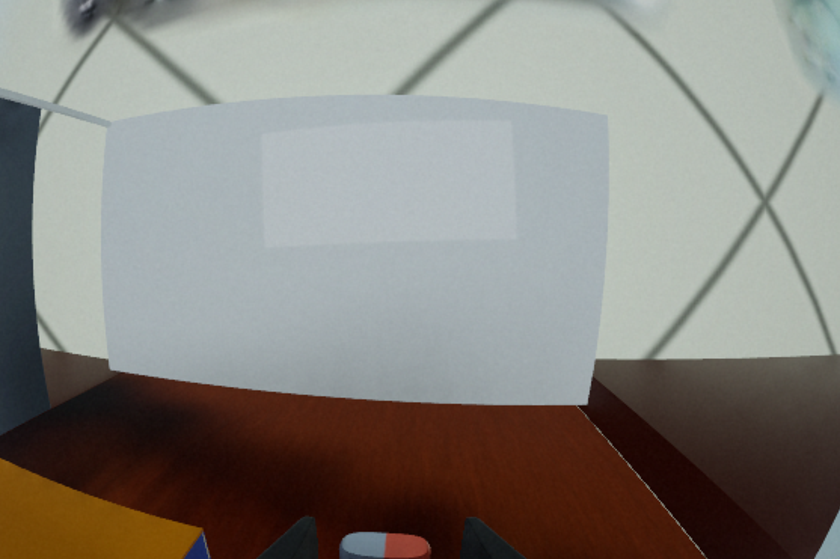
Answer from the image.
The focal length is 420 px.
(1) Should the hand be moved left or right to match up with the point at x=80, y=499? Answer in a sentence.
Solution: From the hand's current position, the point at x=80, y=499 is to the left.
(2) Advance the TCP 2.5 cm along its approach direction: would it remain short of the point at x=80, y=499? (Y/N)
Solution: N
